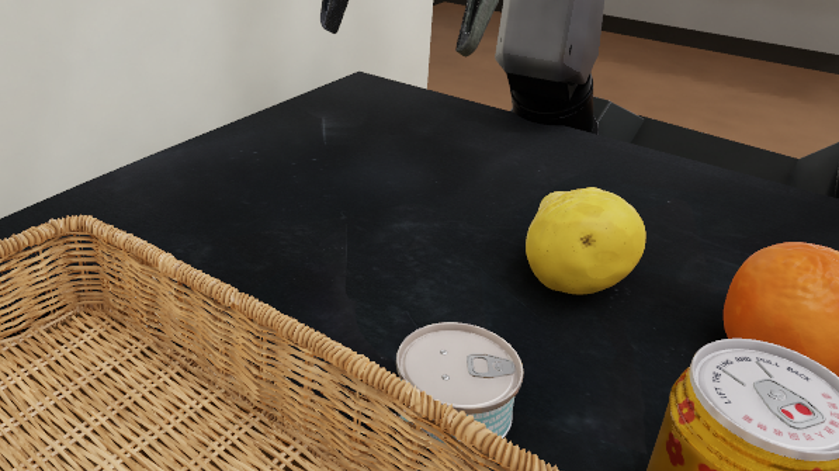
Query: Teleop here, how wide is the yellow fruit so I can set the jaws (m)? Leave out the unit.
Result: 0.069
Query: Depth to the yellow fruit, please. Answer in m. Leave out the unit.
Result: 0.416
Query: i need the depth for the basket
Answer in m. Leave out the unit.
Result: 0.324
